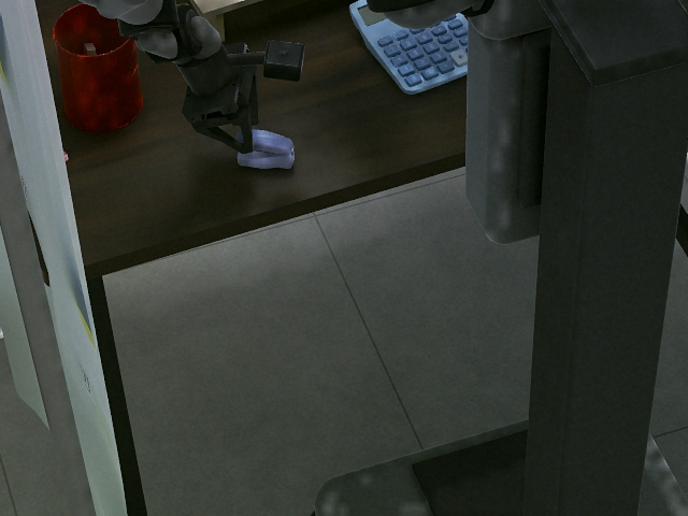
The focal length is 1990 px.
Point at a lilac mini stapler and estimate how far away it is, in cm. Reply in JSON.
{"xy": [274, 153], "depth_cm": 231.7}
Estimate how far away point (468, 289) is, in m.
3.157
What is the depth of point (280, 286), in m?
3.184
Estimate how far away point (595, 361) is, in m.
2.024
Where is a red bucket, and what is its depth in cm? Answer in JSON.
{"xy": [95, 101], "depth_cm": 235.1}
